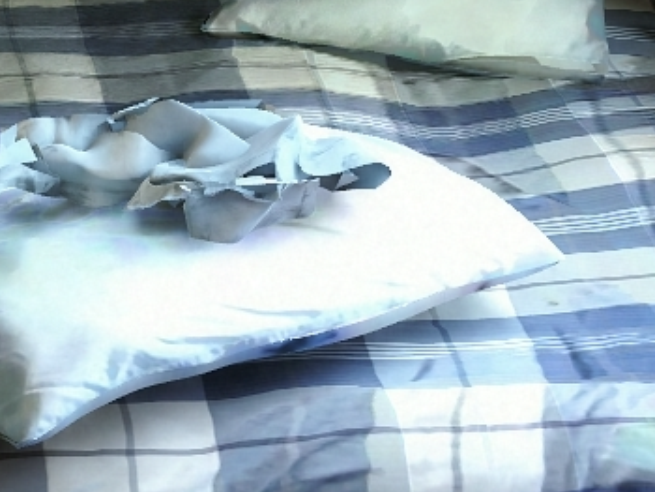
Is point (262,373) more distant from the camera than 7.3 metres?
=> No.
The light grey cloth at pixel (204,169) is how far from the camera, in meters?
=> About 4.31 metres.
how far is point (167,64) from the light grey cloth at pixel (204,169) in real life
I need it in meters.
=> Around 0.81 metres, point to point.
Which sits further from the lens, point (221,423) or point (631,115)?
=> That's point (631,115).
What's the z-distance of point (167,64) from the camera, in meters?
=> Close to 5.11 metres.
Give me the range from the camera to point (451,225). I need it in meters.
=> Somewhere near 4.42 metres.
Report the depth value at point (14,260). I need it in meters.
=> Roughly 4.30 metres.
